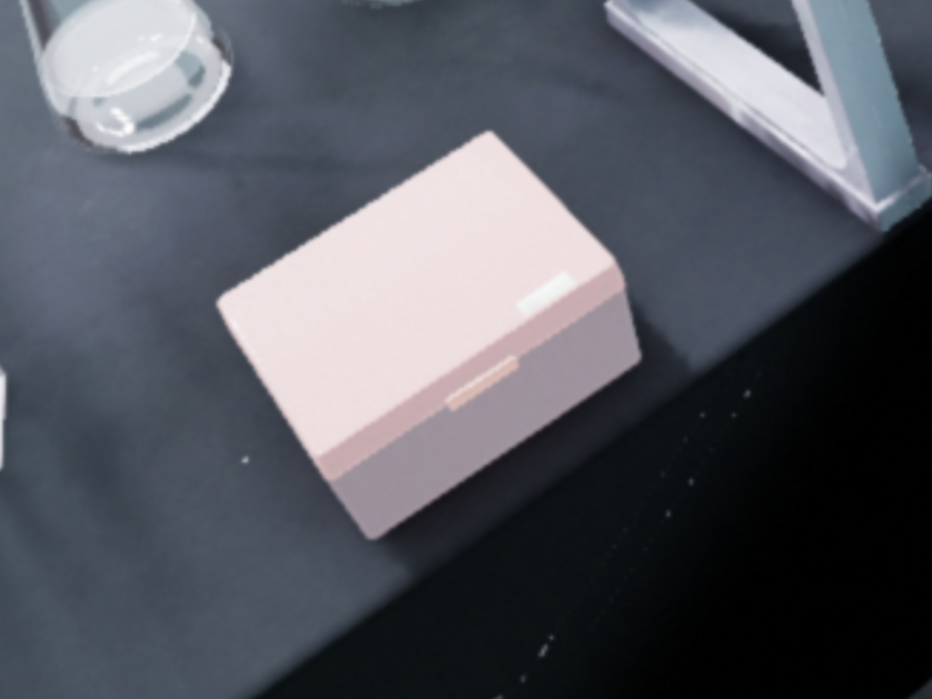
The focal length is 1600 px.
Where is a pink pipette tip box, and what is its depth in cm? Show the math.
Position in the image: (397, 417)
Endpoints: (291, 422), (583, 227)
Size in the image = √((583 - 291)² + (422 - 227)²) = 351 px
Actual size ≈ 11.4 cm
Depth = focal length · actual size / size in the image = 1600 · 11.4 / 351 = 52.0 cm
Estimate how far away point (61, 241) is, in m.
0.674
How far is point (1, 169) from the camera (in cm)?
71.7
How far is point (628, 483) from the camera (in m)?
0.557
